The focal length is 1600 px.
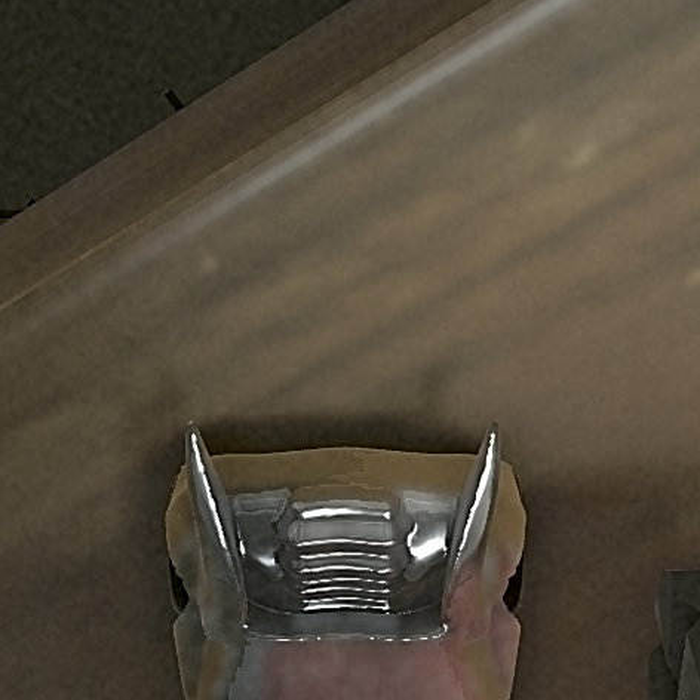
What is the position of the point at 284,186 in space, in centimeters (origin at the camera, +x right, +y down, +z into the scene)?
(-0.5, -1.3, 13.0)

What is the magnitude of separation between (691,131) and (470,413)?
31 millimetres

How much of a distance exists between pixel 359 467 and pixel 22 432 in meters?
0.033

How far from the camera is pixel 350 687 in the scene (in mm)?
130

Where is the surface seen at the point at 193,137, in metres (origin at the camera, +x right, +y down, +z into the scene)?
(-0.014, -0.019, 0.143)

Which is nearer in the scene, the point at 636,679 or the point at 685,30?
the point at 685,30

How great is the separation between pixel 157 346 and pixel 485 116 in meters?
0.034

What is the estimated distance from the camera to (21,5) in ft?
3.330

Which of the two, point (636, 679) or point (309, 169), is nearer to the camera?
point (309, 169)

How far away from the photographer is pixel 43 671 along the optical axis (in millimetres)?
155

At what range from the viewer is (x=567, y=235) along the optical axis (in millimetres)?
132

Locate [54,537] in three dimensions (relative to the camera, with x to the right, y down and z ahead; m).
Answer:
(-0.027, 0.017, 0.148)

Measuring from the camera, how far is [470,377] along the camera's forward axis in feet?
0.455

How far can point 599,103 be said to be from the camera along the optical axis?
0.127m

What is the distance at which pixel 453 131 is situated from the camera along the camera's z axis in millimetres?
128

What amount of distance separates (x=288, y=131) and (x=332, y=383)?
2.3 cm

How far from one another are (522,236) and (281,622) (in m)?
0.037

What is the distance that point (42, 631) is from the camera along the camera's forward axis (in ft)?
0.502

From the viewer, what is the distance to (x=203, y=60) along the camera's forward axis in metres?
1.030

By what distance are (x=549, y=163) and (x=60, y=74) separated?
94.2cm
